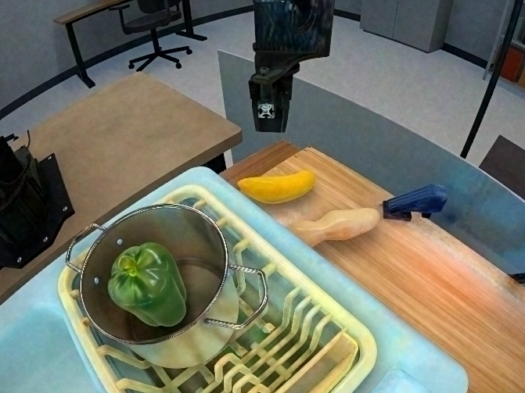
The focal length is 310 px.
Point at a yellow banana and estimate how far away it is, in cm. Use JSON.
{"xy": [260, 189], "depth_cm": 31.5}
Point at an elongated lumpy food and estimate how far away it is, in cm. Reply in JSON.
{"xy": [308, 230], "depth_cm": 28.1}
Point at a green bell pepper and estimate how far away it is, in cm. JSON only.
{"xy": [138, 281], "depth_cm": 16.4}
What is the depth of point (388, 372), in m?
0.151
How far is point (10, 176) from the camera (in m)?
0.278
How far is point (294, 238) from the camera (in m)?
0.207
